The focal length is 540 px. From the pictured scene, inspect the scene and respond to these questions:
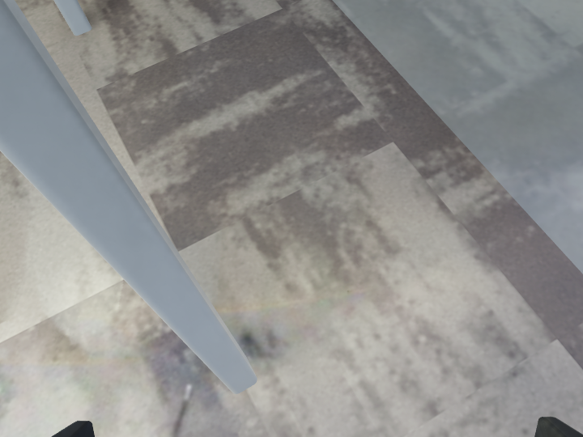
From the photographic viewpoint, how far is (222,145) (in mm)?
1184

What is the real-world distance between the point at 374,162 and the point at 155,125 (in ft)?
1.622

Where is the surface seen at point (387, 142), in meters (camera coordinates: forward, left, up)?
(1.147, -0.204, 0.160)

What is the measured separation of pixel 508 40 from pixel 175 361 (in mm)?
1023

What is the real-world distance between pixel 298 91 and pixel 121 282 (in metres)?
0.569

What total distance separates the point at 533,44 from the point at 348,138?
0.504m

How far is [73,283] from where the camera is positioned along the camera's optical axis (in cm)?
105.0

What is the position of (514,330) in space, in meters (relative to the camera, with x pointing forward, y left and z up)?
(0.923, -0.386, -0.194)

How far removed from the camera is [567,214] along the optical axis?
102.4 cm

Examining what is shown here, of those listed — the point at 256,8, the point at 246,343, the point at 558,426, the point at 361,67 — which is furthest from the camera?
the point at 256,8

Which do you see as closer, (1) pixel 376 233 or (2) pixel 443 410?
(2) pixel 443 410

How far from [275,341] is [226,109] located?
552 mm

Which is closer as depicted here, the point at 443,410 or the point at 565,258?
the point at 443,410

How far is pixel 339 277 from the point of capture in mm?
1004

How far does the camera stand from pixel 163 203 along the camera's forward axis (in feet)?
3.683

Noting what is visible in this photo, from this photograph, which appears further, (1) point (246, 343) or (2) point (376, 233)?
(2) point (376, 233)

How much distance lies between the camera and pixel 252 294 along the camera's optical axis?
3.293 feet

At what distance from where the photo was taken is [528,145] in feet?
3.644

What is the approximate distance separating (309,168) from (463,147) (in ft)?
1.062

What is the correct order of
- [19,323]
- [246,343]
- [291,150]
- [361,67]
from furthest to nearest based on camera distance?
[361,67], [291,150], [19,323], [246,343]

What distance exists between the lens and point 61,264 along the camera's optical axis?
3.522ft

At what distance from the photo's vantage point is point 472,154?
1.111 m

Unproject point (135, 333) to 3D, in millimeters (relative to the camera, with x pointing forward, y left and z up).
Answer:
(987, 281, -208)
